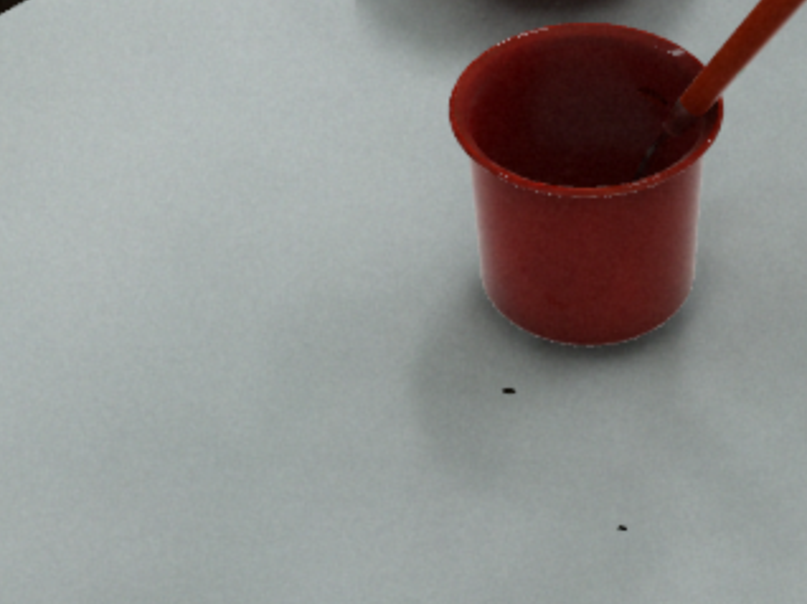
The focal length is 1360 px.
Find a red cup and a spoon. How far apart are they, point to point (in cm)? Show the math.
Red cup: at (600, 277), depth ≈ 45.6 cm
Spoon: at (760, 19), depth ≈ 42.0 cm
Difference across the image ≈ 9.4 cm
Depth difference = 45.6 - 42.0 = 3.6 cm
Distance = √(difference across the image² + depth difference²) = √(9.4² + 3.6²) = 10.1 cm
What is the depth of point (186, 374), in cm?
48.1
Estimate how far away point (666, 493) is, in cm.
43.7
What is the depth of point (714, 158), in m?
0.558
